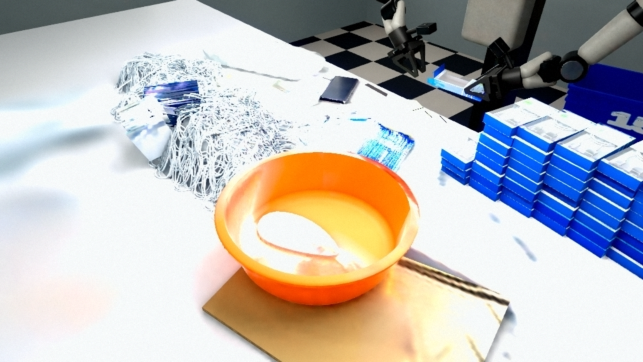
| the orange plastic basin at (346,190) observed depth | 0.899 m |
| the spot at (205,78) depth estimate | 1.329 m |
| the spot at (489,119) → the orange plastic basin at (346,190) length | 0.326 m |
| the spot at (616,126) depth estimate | 1.989 m |
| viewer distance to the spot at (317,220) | 0.860 m |
